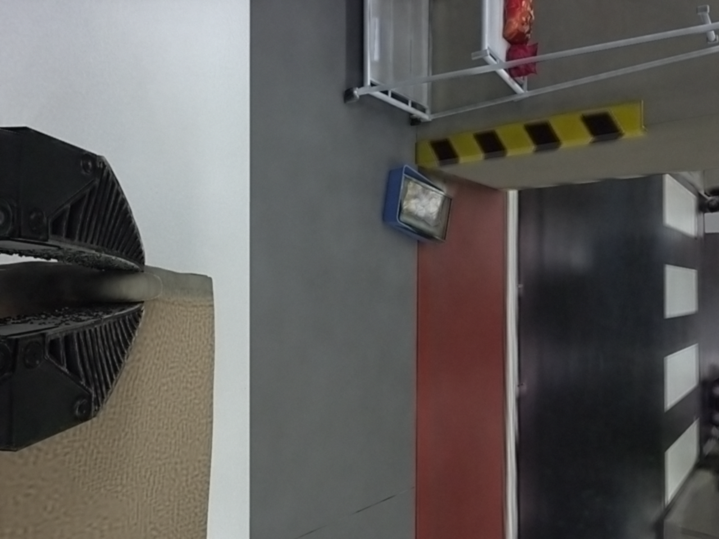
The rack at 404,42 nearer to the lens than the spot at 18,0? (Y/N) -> N
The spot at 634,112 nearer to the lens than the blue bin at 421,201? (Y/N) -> Y
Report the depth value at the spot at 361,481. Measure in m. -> 1.909 m
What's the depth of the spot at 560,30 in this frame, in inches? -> 73.4 in
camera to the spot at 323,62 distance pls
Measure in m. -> 1.793 m
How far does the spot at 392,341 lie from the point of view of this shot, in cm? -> 206.0 cm
